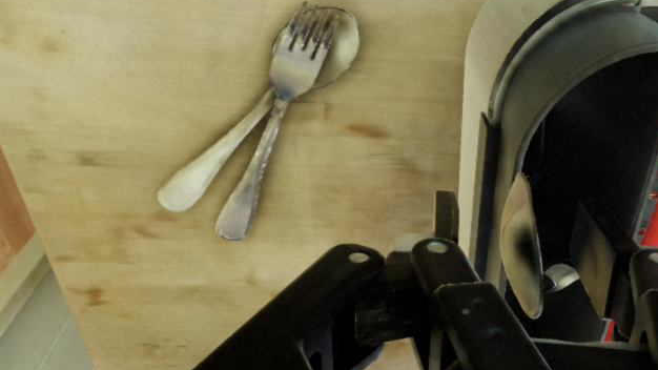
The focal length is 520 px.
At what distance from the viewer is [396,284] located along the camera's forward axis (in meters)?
0.116

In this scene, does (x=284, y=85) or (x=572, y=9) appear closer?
(x=572, y=9)

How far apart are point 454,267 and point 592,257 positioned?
0.055 meters

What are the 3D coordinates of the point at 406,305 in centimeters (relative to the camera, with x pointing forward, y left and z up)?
(11.8, -1.8, -2.8)

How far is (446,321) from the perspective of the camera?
9.3cm

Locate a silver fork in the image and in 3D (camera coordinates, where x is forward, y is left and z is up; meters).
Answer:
[297,80], at (0.323, 0.016, 0.062)

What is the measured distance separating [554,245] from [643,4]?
107 mm

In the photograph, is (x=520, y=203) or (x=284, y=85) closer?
(x=520, y=203)

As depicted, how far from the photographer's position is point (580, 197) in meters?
0.230

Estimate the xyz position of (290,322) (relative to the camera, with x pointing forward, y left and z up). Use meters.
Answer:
(0.096, 0.006, -0.025)

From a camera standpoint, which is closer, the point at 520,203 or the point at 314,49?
the point at 520,203

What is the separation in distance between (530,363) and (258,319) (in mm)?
49

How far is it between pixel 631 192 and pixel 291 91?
0.205 metres

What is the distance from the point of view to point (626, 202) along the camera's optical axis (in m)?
0.190

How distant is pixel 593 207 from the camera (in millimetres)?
145

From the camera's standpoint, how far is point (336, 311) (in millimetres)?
104

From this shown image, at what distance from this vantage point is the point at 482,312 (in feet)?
0.292

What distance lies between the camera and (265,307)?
0.333 feet
